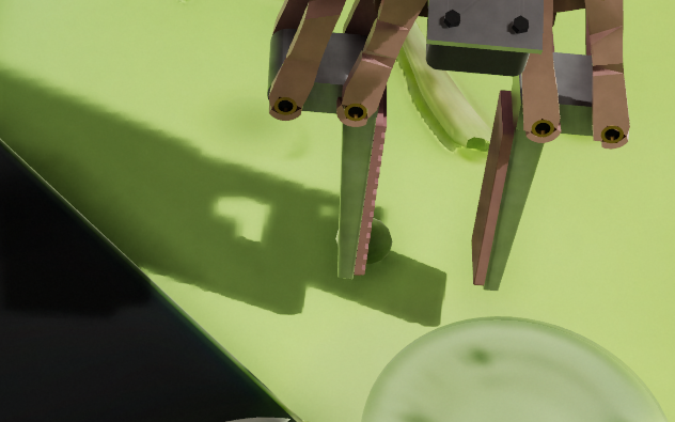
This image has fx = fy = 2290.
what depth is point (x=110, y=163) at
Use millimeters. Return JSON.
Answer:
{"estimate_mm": 689}
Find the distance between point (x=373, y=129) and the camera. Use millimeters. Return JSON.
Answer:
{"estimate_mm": 607}
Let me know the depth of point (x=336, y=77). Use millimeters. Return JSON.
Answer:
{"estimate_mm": 598}
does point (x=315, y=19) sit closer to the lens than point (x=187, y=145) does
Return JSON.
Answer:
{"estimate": true}
